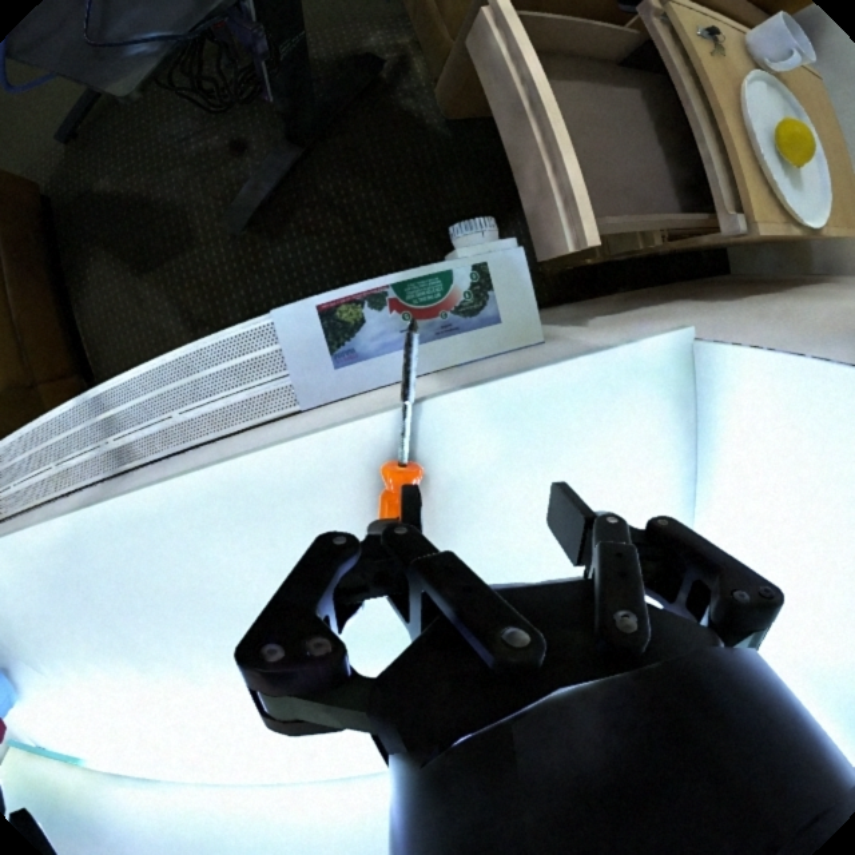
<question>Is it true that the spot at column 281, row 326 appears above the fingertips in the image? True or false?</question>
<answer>true</answer>
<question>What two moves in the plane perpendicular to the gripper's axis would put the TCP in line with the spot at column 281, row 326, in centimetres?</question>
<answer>left: 17.4 cm, up: 7.6 cm</answer>
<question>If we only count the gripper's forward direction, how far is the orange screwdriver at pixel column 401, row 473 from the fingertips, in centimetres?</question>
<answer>9.3 cm</answer>
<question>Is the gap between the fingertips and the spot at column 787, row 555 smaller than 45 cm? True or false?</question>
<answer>true</answer>
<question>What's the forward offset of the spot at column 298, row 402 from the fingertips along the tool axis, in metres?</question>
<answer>0.274 m</answer>
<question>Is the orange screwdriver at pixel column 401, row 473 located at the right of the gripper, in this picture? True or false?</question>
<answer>false</answer>
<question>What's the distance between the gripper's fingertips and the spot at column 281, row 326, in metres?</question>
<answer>0.331 m</answer>
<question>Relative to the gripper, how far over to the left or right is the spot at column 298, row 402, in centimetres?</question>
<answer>left: 15.9 cm</answer>
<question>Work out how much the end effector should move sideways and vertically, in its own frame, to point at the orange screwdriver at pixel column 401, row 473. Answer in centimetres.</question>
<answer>left: 3.8 cm, down: 2.4 cm</answer>
